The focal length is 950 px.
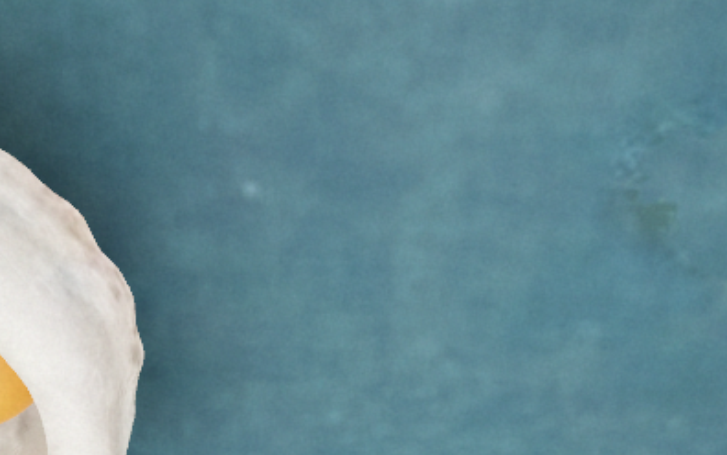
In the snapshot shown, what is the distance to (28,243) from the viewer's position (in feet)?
0.978

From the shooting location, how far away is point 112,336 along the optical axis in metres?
0.324

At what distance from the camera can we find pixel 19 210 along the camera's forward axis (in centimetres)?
30.4

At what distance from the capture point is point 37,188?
0.323m

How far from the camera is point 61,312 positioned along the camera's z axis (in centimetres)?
29.5

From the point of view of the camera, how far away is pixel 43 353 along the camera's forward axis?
11.60 inches

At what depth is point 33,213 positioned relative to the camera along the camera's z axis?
30.9cm
